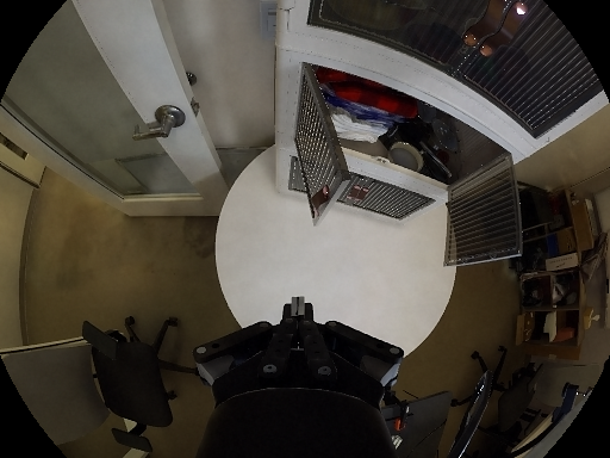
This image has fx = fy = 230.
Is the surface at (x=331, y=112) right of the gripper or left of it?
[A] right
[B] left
[A] right

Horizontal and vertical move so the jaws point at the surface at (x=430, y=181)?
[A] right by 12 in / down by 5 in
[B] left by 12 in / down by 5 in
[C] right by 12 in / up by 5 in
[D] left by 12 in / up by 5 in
[C] right by 12 in / up by 5 in

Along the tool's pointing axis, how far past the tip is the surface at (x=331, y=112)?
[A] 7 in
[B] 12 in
[B] 12 in

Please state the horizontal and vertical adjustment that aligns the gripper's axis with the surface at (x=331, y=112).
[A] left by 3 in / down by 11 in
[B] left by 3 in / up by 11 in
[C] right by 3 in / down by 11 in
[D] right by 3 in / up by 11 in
[D] right by 3 in / up by 11 in

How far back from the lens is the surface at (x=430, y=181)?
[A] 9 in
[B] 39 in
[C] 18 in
[C] 18 in

